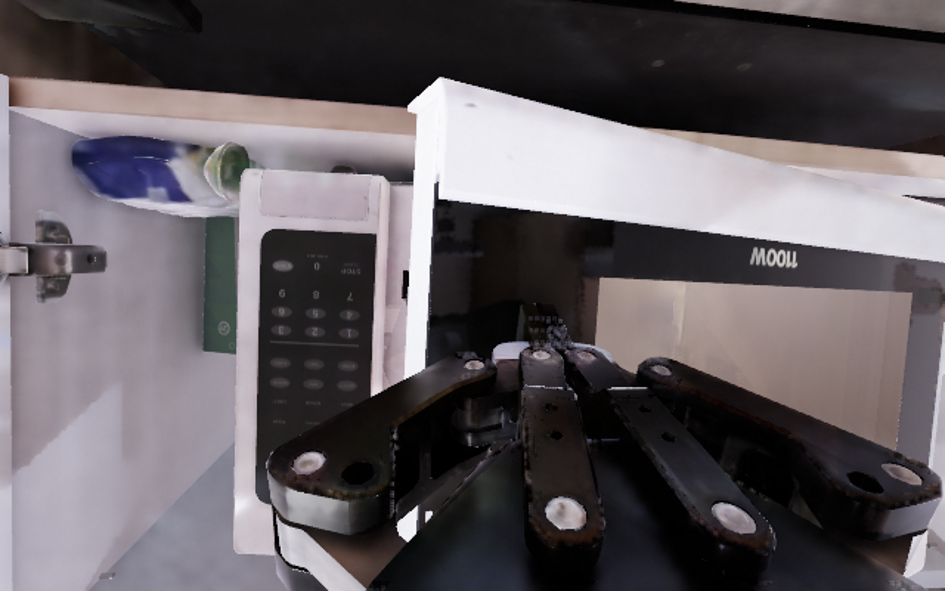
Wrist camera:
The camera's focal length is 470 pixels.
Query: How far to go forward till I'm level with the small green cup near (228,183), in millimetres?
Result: about 210 millimetres
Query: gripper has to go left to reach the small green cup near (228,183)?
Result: yep
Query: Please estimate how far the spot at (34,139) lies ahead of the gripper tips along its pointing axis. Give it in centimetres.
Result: about 16.1 centimetres
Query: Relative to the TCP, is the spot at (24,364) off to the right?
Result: nope
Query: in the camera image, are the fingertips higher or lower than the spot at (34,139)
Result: lower
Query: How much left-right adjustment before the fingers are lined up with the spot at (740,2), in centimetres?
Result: right: 12.8 centimetres
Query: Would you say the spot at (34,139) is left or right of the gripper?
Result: left
